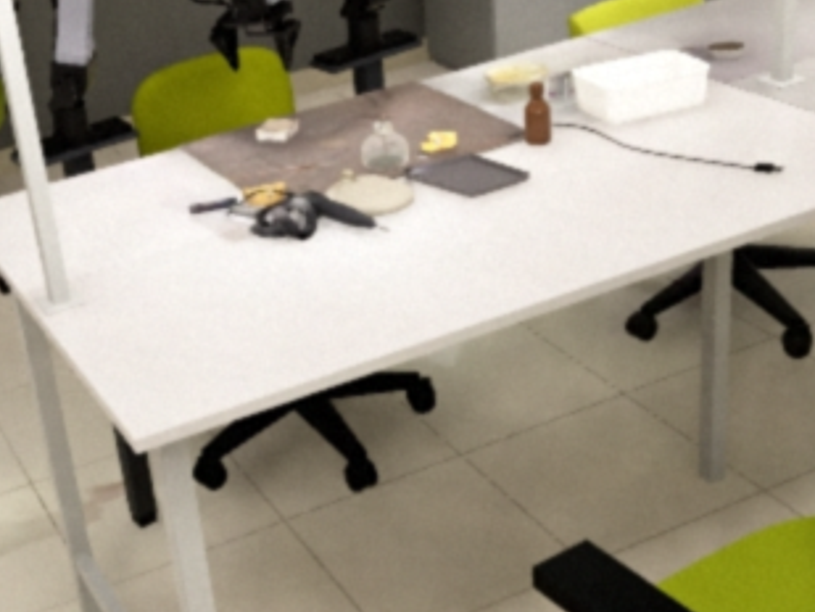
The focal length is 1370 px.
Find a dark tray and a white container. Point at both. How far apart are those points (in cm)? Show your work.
Dark tray: pixel (481, 180), depth ≈ 199.4 cm
White container: pixel (610, 98), depth ≈ 211.7 cm
Gap in the image plane ≈ 26.1 cm
Depth gap = 211.7 - 199.4 = 12.3 cm
Total distance = √(gap in the image plane² + depth gap²) = √(26.1² + 12.3²) = 28.9 cm
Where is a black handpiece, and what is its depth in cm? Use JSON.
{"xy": [275, 214], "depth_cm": 193.3}
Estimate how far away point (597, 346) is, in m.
3.049
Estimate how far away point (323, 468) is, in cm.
276.0
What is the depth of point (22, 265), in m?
1.947
